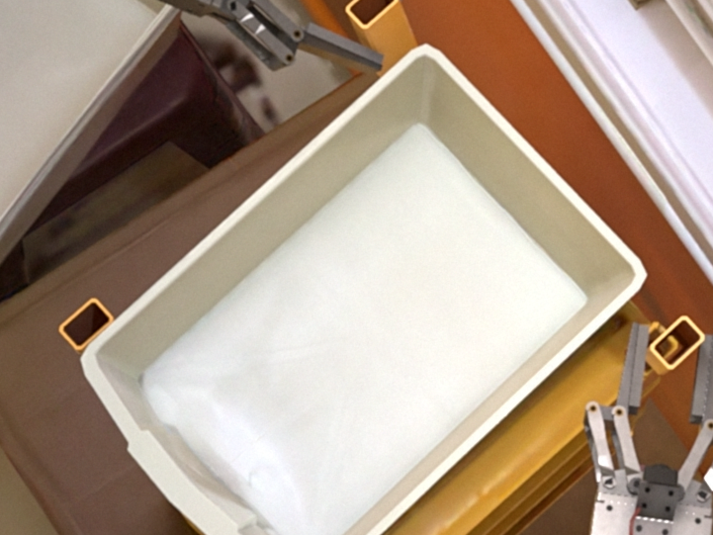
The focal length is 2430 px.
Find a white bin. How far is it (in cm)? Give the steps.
Position in the image: (298, 385)
Opposite edges: (169, 501), (536, 153)
Size in pixels = sqrt((536 - 169)^2 + (501 - 153)^2) = 506 px
True size: about 35.7 cm
Distance = focal length * true size / size in pixels = 2430 * 35.7 / 506 = 171.4 cm
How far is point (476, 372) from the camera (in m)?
1.824
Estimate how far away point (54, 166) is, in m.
2.168
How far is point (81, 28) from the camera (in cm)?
230.4
